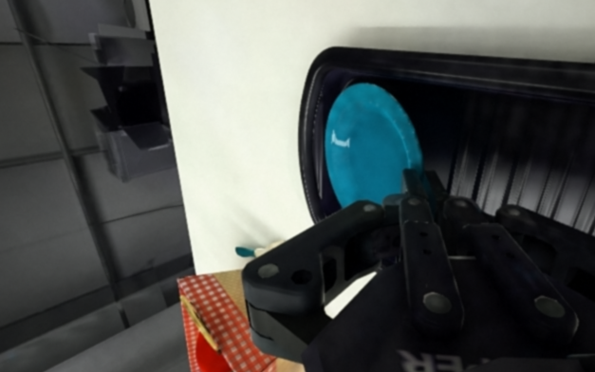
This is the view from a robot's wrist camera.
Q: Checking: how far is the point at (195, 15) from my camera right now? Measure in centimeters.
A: 42.6
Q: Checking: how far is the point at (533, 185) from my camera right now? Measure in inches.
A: 5.8
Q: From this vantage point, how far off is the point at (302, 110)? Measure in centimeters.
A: 24.9
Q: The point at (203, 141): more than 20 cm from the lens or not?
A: Yes
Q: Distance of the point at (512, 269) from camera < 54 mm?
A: No
